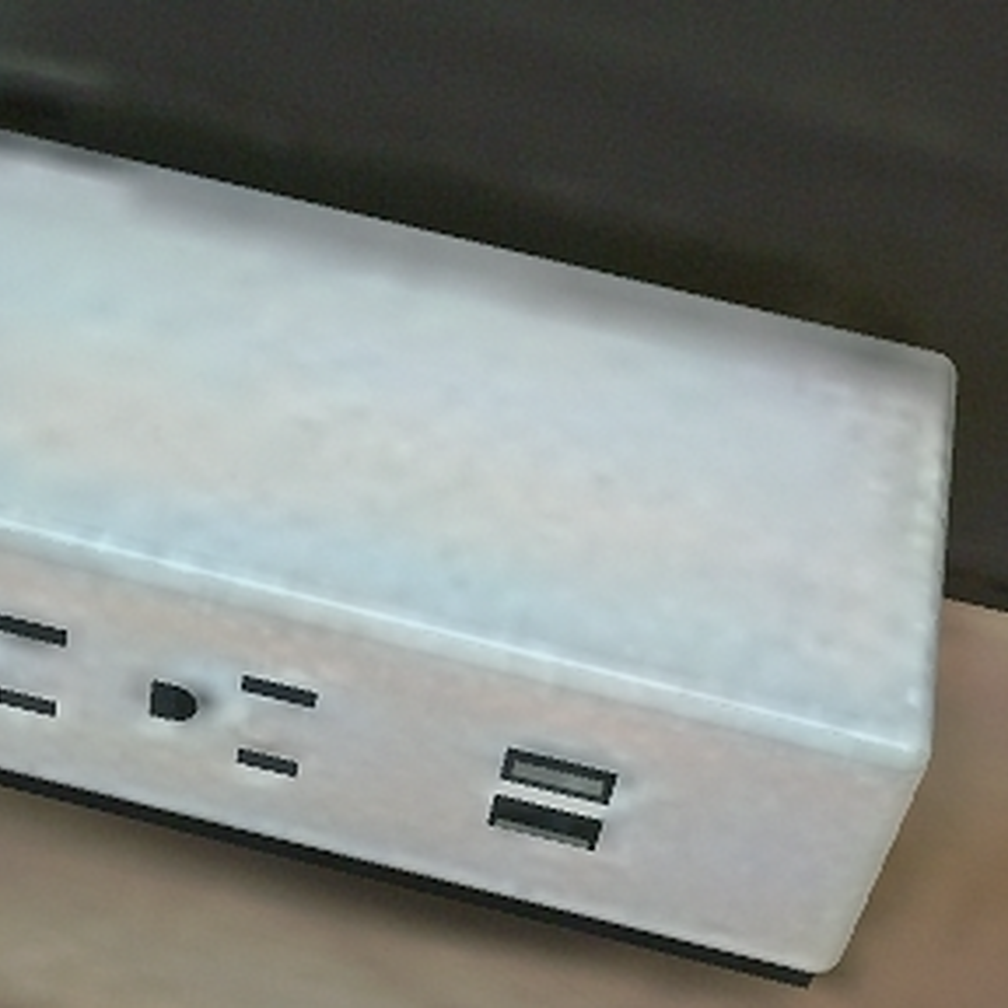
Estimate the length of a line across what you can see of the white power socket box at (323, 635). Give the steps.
Physical span ≈ 8.2 cm
Edge pixels: (269, 853), (425, 231)
Span in pixels = sqrt((425 - 269)^2 + (853 - 231)^2) = 641 px
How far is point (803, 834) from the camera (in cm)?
30.0
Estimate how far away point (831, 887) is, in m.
0.305
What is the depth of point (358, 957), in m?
0.317
